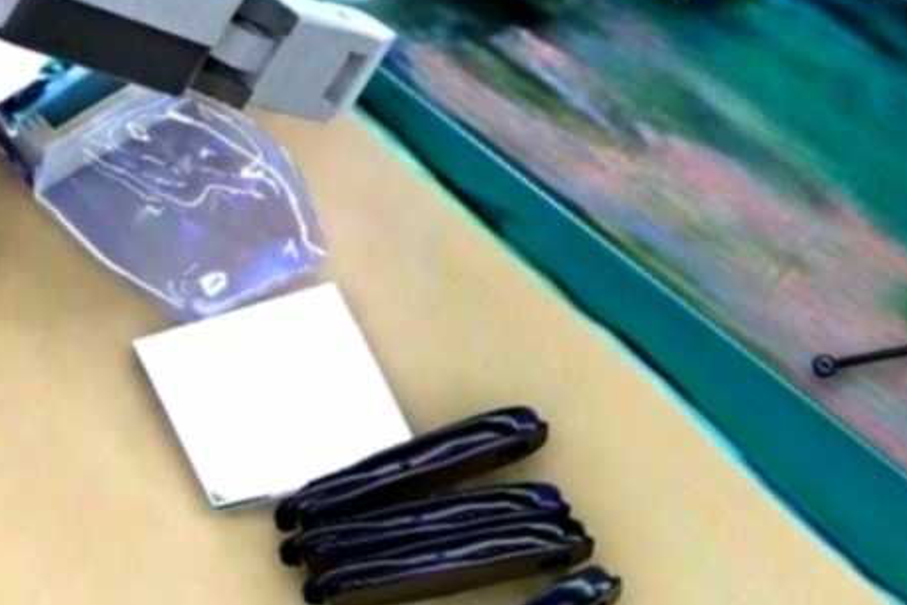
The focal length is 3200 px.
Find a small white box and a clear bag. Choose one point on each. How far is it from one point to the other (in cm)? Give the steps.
Small white box: at (226, 384), depth ≈ 123.2 cm
Clear bag: at (251, 228), depth ≈ 124.0 cm
Difference across the image ≈ 6.1 cm
Depth difference = 124.0 − 123.2 = 0.8 cm
Total distance = √(difference across the image² + depth difference²) = √(6.1² + 0.8²) = 6.2 cm
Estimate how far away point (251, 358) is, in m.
1.236
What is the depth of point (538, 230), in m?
1.256
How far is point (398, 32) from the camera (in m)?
1.315
